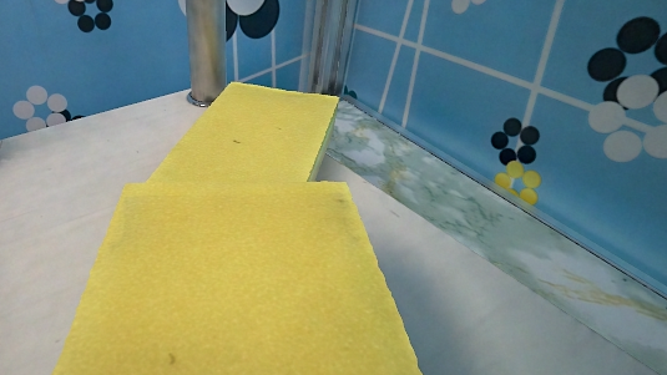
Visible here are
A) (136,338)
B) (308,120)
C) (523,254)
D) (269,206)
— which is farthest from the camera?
(523,254)

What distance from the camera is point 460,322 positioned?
6.77 inches

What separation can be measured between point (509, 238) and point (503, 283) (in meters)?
0.138

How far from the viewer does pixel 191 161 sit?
0.194 meters

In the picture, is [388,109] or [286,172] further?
[388,109]

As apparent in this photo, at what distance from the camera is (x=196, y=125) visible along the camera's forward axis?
0.222 metres

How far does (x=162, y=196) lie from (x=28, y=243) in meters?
0.102

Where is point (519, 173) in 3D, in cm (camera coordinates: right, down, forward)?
(14.0, -0.8, 39.9)

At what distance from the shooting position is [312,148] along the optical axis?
0.712 ft

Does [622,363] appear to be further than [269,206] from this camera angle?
Yes

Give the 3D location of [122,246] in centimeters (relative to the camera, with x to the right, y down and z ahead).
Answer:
(-5.2, 1.4, 9.6)

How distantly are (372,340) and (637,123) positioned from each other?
0.310m

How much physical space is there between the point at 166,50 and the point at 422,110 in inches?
9.96

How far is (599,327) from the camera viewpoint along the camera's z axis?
0.887 ft

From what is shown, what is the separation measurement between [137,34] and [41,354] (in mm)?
331

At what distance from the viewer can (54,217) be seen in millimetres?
181

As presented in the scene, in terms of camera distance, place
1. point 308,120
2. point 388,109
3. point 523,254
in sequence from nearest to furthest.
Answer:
point 308,120
point 523,254
point 388,109

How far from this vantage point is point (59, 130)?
24.2 cm

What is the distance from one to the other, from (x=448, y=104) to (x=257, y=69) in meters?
0.199

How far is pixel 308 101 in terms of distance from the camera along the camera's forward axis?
0.259m

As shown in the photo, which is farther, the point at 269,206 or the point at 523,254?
the point at 523,254

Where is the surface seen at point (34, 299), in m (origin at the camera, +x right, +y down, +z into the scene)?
(-0.117, 0.043, 0.143)

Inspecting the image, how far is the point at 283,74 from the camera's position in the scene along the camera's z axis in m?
0.510
